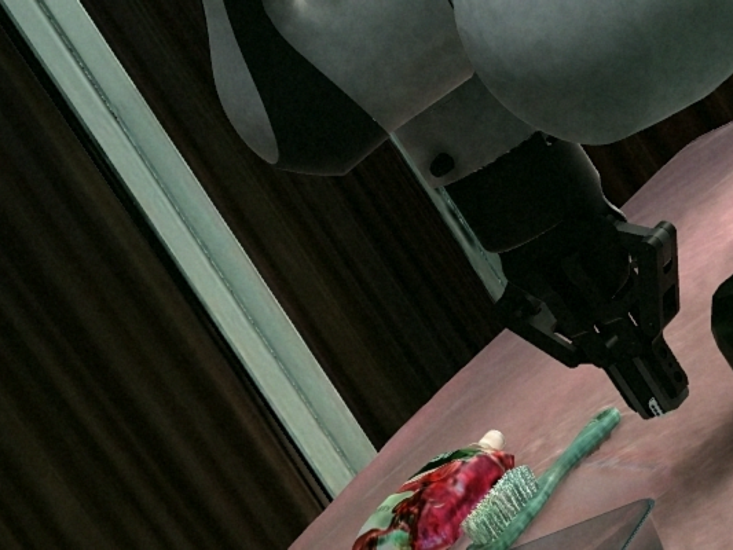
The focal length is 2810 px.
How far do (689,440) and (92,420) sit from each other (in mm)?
530

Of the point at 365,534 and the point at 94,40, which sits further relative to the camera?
the point at 94,40

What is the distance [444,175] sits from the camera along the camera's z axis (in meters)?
1.501

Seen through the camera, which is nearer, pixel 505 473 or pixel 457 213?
pixel 505 473

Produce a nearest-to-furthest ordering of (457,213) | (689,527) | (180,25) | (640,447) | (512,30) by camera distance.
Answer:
(512,30), (689,527), (640,447), (180,25), (457,213)

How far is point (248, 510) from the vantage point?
2152 mm

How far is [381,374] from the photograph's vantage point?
228.8 cm

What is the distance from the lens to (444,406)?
84.71 inches

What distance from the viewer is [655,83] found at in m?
1.027

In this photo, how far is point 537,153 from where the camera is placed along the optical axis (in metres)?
1.496

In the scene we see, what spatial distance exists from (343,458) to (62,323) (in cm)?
26.1

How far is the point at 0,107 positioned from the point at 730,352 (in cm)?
65.9

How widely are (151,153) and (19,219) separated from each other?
0.411 ft

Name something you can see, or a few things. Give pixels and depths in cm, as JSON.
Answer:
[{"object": "green brush", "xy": [487, 525], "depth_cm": 174.4}]

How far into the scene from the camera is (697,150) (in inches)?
94.26

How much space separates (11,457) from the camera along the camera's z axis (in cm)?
201.2

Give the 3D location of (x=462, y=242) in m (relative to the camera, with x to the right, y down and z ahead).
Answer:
(0.085, -0.029, 2.496)

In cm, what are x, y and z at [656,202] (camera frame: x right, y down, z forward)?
(23.9, -6.0, 231.8)
